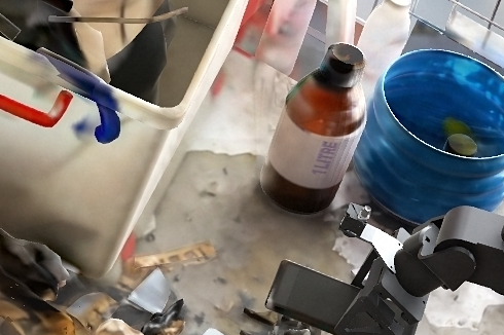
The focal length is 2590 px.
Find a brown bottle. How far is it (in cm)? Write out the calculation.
Pixel: (315, 117)
Edges: (275, 128), (351, 158)
Size in the image = sqrt((351 - 275)^2 + (158 - 128)^2) = 82 px
True size ≈ 9.7 cm
Distance from the camera = focal length * true size / size in the image = 2590 * 9.7 / 82 = 306.4 cm
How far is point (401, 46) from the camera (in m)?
3.278
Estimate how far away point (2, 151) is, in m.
2.838
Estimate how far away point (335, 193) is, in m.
3.137
